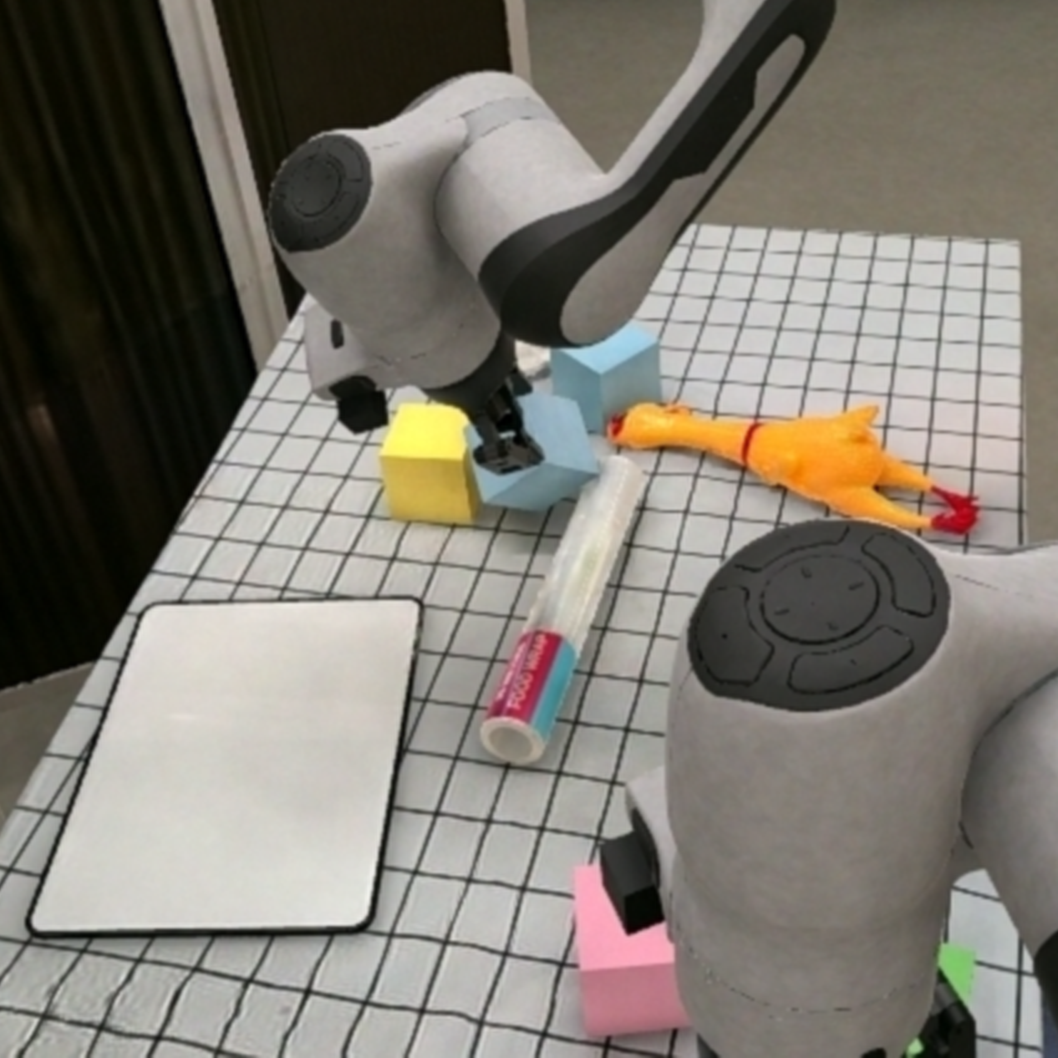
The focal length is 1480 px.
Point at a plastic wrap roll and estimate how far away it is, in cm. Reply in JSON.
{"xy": [541, 673], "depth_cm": 105.2}
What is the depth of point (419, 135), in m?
0.827
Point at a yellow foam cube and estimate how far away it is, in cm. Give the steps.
Location: (436, 444)
Endpoints: (429, 405), (429, 522)
Apparent size = 522 − 405 = 117 px
Actual size ≈ 9.9 cm
Depth = focal length × actual size ÷ apparent size = 1480 × 9.9 ÷ 117 = 125.2 cm
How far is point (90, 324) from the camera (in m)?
1.617
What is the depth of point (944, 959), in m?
0.833
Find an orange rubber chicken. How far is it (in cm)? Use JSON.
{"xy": [775, 449], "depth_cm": 124.4}
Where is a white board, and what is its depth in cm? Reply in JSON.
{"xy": [304, 767], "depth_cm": 104.4}
